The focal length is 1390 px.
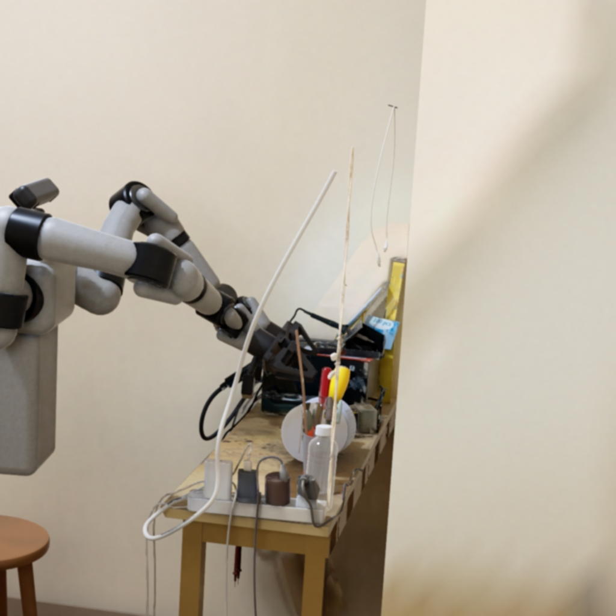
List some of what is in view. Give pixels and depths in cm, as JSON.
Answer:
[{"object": "long yellow bar", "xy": [399, 266], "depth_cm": 340.5}]

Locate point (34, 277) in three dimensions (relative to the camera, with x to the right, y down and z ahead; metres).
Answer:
(-0.502, -0.057, 2.544)

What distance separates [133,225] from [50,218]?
0.467 m

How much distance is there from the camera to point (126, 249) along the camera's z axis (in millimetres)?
2454

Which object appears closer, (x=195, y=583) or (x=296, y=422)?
(x=195, y=583)

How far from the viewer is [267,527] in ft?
8.373

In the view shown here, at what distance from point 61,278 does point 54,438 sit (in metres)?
0.353

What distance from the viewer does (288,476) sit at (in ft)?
8.378

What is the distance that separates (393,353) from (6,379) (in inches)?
45.29

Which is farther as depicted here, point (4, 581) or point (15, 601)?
point (15, 601)

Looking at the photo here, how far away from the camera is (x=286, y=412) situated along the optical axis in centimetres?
327.2

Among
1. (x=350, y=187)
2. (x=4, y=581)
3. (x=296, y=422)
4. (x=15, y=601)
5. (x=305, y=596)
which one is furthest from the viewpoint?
(x=15, y=601)

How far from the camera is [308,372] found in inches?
108.75

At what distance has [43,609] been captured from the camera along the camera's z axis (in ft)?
12.420

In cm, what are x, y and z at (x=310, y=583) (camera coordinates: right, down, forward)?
(0.5, 51.2, 257.6)

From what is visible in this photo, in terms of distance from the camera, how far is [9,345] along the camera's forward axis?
258.5 centimetres

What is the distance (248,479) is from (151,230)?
71.2 centimetres

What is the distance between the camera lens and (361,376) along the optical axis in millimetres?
3300
